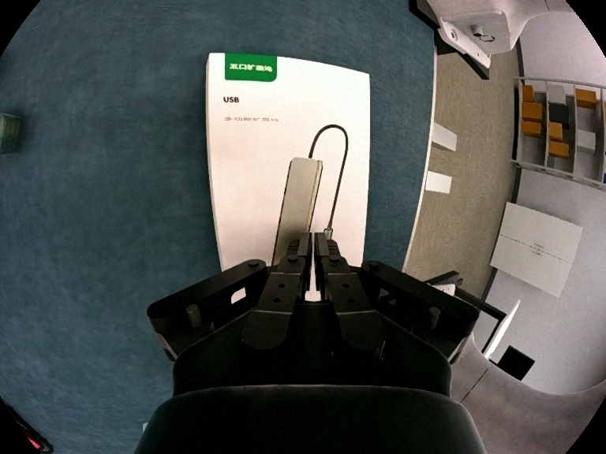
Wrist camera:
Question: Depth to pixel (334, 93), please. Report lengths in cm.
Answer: 14.0 cm, roughly.

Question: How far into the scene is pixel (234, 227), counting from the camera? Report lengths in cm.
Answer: That's 13.8 cm.

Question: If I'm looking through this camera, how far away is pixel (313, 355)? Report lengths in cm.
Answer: Depth: 6.0 cm.

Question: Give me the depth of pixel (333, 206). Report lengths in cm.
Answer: Approximately 16.6 cm.

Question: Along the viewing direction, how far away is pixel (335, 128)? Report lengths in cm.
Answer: Around 14.9 cm.

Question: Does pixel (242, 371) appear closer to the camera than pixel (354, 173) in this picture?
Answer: Yes

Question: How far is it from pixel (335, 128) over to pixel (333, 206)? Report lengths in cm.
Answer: I'd say 5.5 cm.

